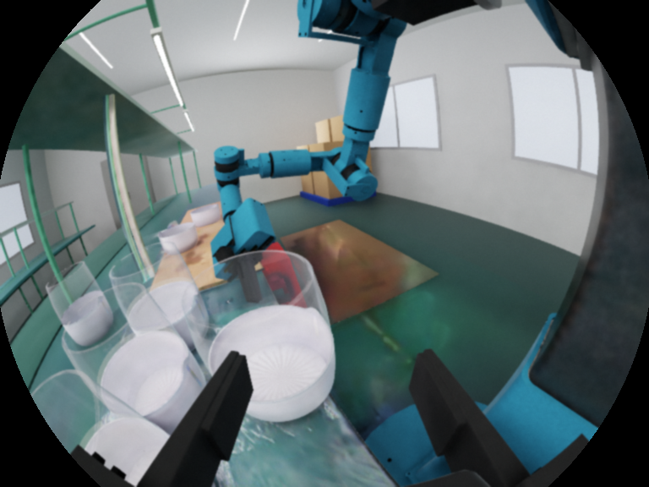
Distance, the white oval container near 181,238 to the rounded container near 260,285?
A) 134 millimeters
B) 606 millimeters
C) 285 millimeters
-> B)
Distance, the spot at 415,327 to the spot at 231,208?
A) 3357 millimeters
B) 5494 millimeters
C) 1253 millimeters
D) 2051 millimeters
-> C)
Distance, the spot at 370,376 to the spot at 95,267?
A) 1529 millimeters
B) 2724 millimeters
-> A)
Distance, the spot at 375,82 to the spot at 340,167?
A) 316 millimeters
B) 222 millimeters
-> B)
The white oval container near 181,238 and the rounded container near 260,285: which is further from the camera?
A) the white oval container
B) the rounded container
-> A)
At what distance from the camera does the spot at 340,167 appear?
A) 524 millimeters
B) 882 millimeters
C) 1485 millimeters
-> A)
